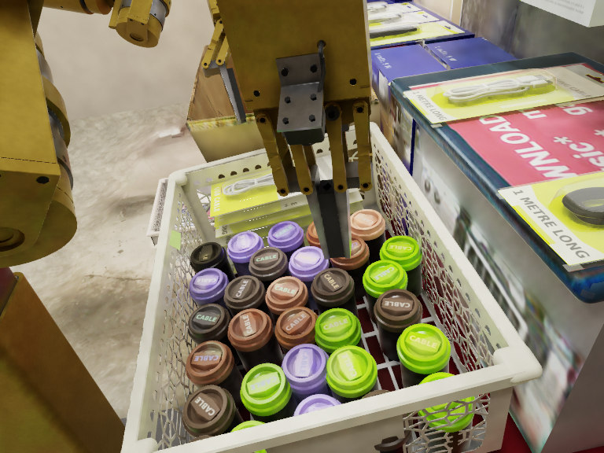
Question: As seen in the photo, which lies farther from the camera: the white basket at column 337, row 432 or point column 119, row 257?
Answer: Point column 119, row 257

Question: How far does point column 69, row 218 lie from the point of view of this shot, in cm?
Answer: Roughly 23 centimeters

Question: Roughly how far is point column 557, row 325 from the white basket at column 337, row 432 in the actual scene, in cm?
Answer: Roughly 19 centimeters

Question: Please identify which of point column 523, row 259 and point column 86, row 300 is nearest the camera.
Answer: Point column 523, row 259

Question: Check which of point column 108, row 307 and point column 557, row 325 is farther from the camera.
Answer: Point column 108, row 307

Question: Point column 438, row 19 is how far from the camera, in cm?
Answer: Roughly 89 centimeters

